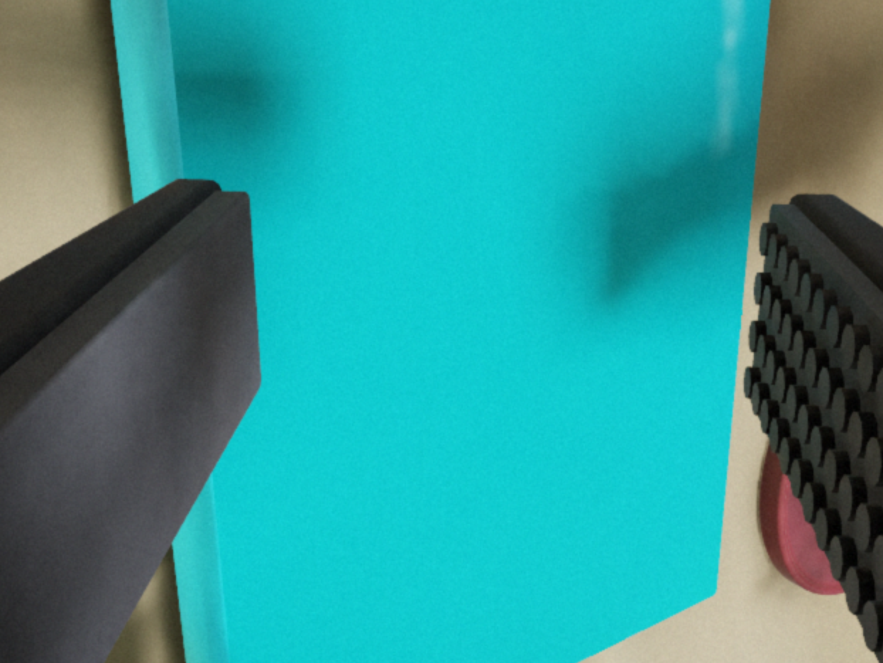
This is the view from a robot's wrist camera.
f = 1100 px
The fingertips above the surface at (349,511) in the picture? Yes.
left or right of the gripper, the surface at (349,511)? The answer is left.
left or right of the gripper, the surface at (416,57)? The answer is left.
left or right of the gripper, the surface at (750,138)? The answer is right.
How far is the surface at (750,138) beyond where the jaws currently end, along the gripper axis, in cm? 11.7 cm.
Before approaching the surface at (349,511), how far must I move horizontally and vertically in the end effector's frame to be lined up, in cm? It's 2.7 cm left and 5.8 cm down.
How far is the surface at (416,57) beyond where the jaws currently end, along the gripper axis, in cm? 6.7 cm along the approach axis.
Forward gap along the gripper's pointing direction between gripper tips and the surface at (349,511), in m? The surface at (349,511) is 0.058 m ahead.
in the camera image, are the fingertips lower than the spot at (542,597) No.
